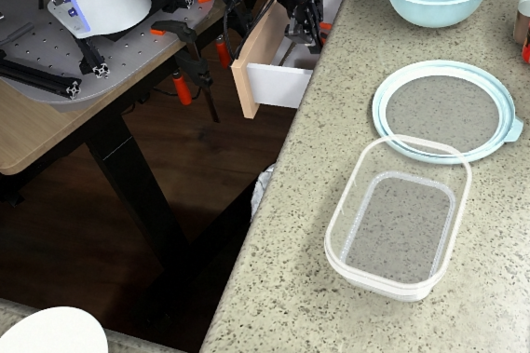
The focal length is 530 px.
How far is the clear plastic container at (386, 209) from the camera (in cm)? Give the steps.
Physical size ≈ 19.0 cm
Opposite edges: (372, 291), (423, 138)
Size in the image = sqrt((423 - 372)^2 + (291 - 138)^2) = 161 px
Distance from the camera = focal length * physical size / size in the image = 530 * 19.0 / 161 = 62.5 cm
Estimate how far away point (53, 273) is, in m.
1.66
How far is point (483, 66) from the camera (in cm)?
78.6
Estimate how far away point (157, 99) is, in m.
2.13
